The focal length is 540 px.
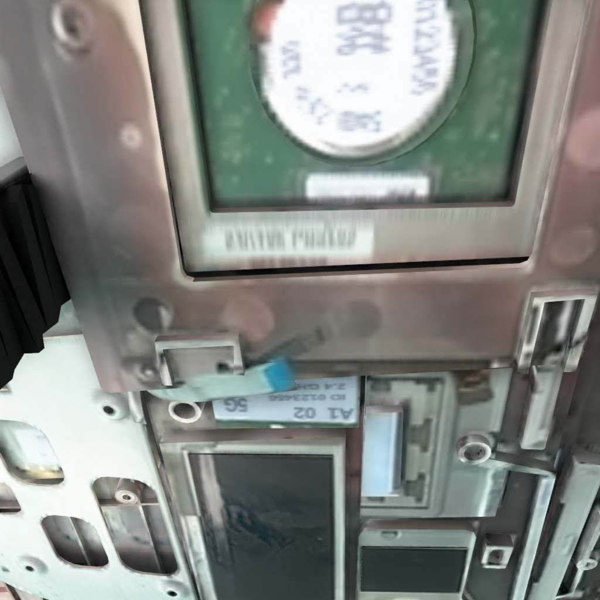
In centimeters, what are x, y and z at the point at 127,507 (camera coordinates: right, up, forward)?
(-4.5, -5.4, 14.0)

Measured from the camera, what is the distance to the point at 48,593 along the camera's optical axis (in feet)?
0.504

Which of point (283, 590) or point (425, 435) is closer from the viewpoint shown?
point (425, 435)

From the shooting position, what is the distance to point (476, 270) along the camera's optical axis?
0.078 metres

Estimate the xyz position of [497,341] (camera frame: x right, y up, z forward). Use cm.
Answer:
(3.1, -0.6, 8.4)

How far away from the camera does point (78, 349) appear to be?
0.336 ft

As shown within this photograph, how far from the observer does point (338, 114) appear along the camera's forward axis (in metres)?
0.070

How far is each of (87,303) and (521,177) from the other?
6.6cm

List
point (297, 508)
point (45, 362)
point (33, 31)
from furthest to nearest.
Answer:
point (297, 508) > point (45, 362) > point (33, 31)

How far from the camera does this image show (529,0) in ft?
0.207

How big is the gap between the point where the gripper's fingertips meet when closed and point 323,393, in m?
0.036

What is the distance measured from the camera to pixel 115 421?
0.367ft

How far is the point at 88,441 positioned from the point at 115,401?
0.052 feet

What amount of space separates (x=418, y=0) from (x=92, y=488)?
0.388 ft

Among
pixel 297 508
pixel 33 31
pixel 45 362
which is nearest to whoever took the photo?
pixel 33 31

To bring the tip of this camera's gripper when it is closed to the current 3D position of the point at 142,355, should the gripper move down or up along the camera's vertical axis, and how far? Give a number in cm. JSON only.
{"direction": "down", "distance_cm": 2.2}

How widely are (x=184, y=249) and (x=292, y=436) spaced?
0.052 m

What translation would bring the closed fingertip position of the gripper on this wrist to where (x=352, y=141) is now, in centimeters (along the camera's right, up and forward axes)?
(0.2, 0.8, -1.1)

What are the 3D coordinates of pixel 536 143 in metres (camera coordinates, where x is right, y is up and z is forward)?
(0.031, 0.020, 0.070)

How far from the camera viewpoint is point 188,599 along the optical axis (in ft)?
0.477

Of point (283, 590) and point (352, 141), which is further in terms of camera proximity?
point (283, 590)

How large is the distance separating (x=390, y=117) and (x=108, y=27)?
0.036m

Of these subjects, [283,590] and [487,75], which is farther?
[283,590]

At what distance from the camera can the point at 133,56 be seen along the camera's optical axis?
0.214 ft

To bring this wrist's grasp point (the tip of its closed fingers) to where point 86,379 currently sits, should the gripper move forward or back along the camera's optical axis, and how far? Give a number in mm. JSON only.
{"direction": "forward", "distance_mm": 23}

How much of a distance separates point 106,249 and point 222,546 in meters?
0.090

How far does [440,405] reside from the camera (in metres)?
0.108
